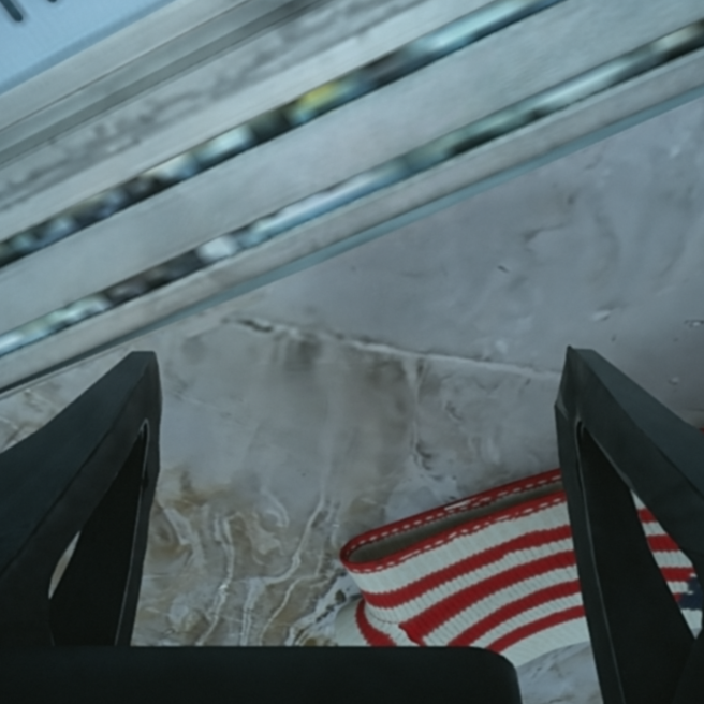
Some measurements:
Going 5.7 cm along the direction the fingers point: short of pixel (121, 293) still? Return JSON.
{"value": true}

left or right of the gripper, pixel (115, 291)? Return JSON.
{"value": "left"}

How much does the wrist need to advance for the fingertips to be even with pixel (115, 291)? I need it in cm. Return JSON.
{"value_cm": 11.6}

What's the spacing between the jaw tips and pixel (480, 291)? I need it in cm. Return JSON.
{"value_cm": 13.3}

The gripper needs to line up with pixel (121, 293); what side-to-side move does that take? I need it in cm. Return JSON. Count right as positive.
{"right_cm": -7.4}

